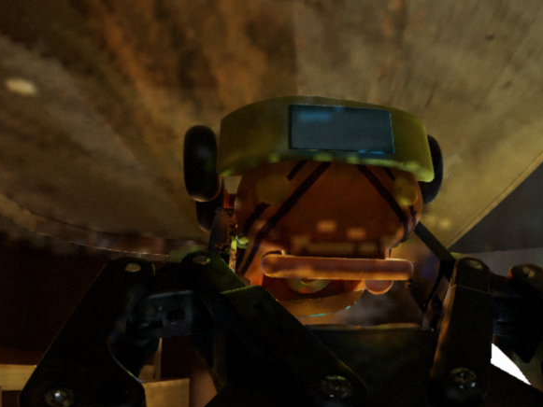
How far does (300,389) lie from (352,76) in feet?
0.543

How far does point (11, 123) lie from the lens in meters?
0.234

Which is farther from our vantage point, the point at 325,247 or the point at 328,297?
the point at 328,297

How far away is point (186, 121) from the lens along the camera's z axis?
0.243 meters

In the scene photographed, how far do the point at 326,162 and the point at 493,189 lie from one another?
28.3cm

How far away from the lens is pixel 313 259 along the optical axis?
123mm

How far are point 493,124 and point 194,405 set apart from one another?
0.478 metres

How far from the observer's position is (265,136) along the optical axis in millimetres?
129

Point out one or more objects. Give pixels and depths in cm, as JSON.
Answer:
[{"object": "orange toy car", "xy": [305, 163], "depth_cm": 12.8}]

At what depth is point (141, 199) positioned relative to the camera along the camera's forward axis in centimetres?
36.2

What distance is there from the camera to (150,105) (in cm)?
22.5

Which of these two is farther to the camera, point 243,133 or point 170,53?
point 170,53

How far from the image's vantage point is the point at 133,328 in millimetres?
112

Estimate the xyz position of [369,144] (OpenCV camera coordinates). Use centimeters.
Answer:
(2.9, -1.7, 12.5)

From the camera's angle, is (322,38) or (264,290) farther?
(322,38)

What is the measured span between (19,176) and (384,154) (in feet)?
0.986

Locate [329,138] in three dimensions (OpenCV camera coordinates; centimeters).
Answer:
(1.7, -1.9, 12.4)

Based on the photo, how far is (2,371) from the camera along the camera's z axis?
203mm
